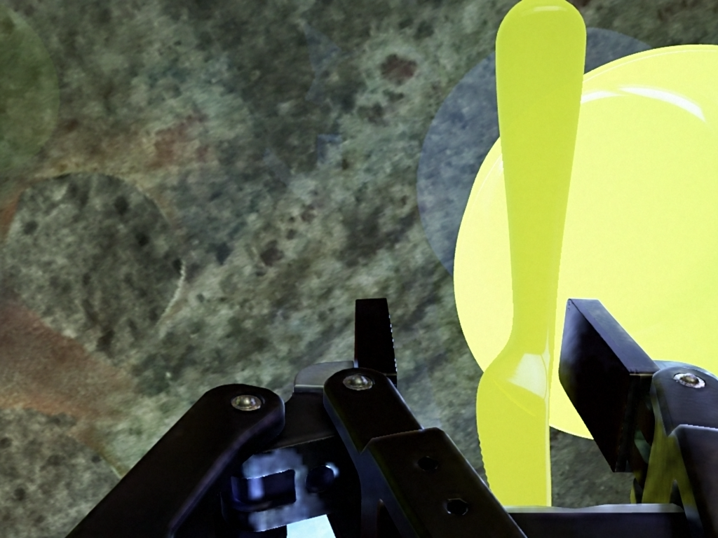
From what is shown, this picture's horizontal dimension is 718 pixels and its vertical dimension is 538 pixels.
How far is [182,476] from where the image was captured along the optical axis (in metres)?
0.10

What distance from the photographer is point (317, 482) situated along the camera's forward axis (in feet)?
0.40

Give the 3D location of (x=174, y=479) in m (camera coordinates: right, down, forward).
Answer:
(-0.025, 0.028, 0.096)

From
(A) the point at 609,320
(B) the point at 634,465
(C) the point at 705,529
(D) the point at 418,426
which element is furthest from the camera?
(A) the point at 609,320

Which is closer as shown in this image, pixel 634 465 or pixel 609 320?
pixel 634 465

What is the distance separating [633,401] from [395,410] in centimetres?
4.9

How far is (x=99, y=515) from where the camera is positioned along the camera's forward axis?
9.0cm

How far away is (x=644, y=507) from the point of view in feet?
0.32

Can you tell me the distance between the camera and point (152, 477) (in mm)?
97

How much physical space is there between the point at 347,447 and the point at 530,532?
3.1cm

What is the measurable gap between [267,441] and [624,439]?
0.224ft

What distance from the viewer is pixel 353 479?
0.12m

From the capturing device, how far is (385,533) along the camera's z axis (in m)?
0.10

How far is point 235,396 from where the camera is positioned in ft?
0.38

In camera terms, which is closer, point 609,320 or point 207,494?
point 207,494

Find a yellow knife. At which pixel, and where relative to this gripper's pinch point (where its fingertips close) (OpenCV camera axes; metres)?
(515,407), offset (0.020, 0.026, 0.046)

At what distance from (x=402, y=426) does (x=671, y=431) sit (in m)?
0.04

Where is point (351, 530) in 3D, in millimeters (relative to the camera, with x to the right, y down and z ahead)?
(-1, 44, 120)
